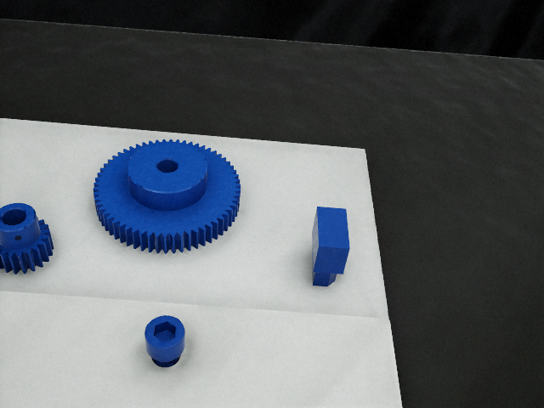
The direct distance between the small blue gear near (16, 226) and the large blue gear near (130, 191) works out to 48 mm.
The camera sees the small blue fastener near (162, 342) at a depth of 182 mm.
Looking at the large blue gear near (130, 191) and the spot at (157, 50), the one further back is the spot at (157, 50).
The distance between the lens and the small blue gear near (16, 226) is 218 mm.
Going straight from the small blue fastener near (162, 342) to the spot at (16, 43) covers 250 mm.
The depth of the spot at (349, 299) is 234 mm.
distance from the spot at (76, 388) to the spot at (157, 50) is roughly 234 mm
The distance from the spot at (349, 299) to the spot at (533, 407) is 74 mm.
